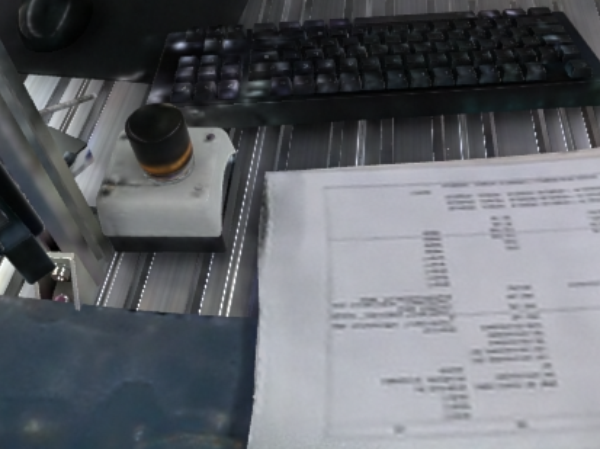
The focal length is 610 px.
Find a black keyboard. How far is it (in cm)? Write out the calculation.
Location: (522, 69)
Endpoints: (154, 80), (595, 55)
Size in pixels = sqrt((595 - 154)^2 + (80 - 55)^2) = 442 px
Physical size ≈ 35.9 cm
Depth = focal length * physical size / size in pixels = 610 * 35.9 / 442 = 49.5 cm
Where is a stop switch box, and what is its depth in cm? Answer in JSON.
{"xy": [170, 198], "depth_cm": 37.3}
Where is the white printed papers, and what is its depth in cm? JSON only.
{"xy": [562, 265], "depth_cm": 38.8}
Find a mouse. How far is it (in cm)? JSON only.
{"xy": [55, 15], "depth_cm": 53.9}
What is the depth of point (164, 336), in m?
0.367
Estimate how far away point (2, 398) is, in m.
0.338
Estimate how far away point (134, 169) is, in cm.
38.9
